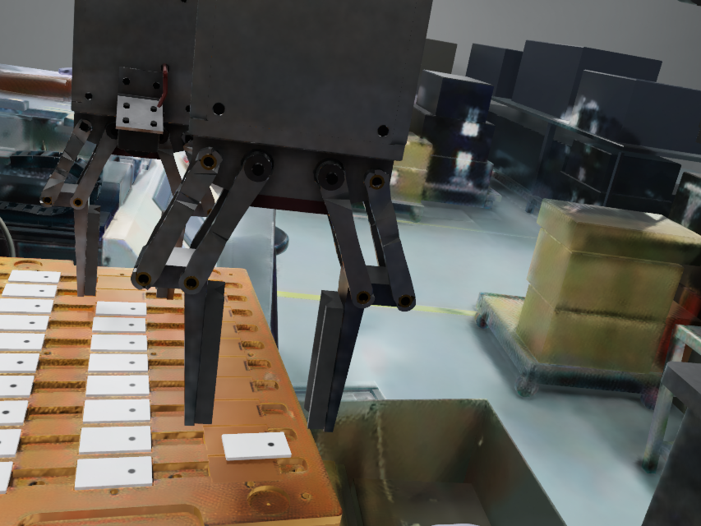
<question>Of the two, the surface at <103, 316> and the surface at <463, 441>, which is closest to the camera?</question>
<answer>The surface at <103, 316> sits closer.</answer>
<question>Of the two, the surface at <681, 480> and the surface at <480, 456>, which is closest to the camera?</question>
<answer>The surface at <681, 480> sits closer.</answer>
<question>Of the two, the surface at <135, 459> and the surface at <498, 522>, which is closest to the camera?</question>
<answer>The surface at <135, 459> sits closer.</answer>
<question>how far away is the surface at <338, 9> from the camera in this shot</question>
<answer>The depth is 235 millimetres.</answer>
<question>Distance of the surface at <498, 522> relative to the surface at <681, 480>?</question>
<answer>Roughly 825 millimetres in a straight line.</answer>
